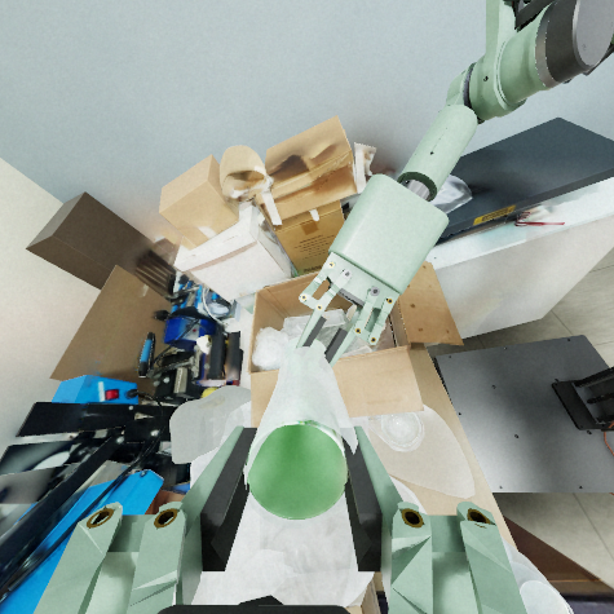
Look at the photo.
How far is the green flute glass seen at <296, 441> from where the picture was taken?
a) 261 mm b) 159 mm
b

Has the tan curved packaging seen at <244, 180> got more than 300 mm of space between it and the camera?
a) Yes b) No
a

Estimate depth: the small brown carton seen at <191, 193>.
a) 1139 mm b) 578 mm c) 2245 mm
b

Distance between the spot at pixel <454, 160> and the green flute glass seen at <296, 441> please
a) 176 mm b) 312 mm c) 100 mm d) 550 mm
b

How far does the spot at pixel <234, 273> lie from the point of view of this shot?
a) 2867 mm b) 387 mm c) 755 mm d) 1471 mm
c

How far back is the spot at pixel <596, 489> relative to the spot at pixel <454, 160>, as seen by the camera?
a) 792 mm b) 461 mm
b

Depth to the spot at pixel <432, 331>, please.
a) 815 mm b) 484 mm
b

